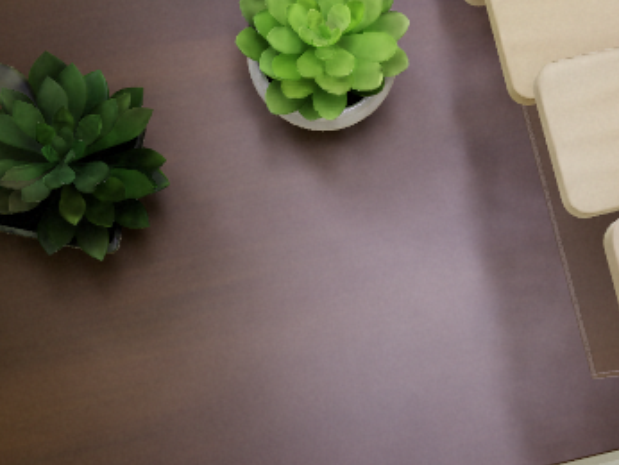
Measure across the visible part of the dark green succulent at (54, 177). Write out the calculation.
Actual size ≈ 7.2 cm
Opposite edges: (30, 237), (98, 69)
Size in pixels = √((98 - 30)² + (237 - 69)²) = 181 px
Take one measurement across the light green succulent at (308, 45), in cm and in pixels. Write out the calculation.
Actual size ≈ 6.4 cm
Opposite edges: (250, 75), (391, 5)
Size in pixels = √((391 - 250)² + (75 - 5)²) = 157 px
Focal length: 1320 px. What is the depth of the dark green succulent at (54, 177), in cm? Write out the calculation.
Depth = focal length × actual size / size in pixels = 1320 × 7.2 / 181 = 52.5 cm
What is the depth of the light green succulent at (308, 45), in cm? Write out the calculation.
Depth = focal length × actual size / size in pixels = 1320 × 6.4 / 157 = 53.8 cm
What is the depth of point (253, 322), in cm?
56.6
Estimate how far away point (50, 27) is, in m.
0.567
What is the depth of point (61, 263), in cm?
55.8
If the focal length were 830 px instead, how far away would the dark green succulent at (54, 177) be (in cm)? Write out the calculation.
Depth = focal length × actual size / size in pixels = 830 × 7.2 / 181 = 33.0 cm
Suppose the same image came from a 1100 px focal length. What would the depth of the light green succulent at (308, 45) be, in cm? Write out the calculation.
Depth = focal length × actual size / size in pixels = 1100 × 6.4 / 157 = 44.8 cm
